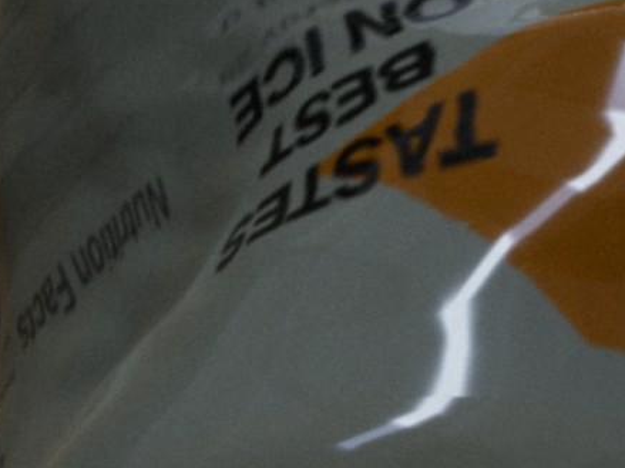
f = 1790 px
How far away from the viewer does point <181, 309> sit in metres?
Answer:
0.114 metres.
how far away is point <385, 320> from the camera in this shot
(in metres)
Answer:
0.102 metres.
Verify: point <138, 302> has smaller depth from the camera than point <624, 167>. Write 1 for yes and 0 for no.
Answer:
0
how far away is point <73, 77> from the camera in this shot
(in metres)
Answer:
0.143 metres.
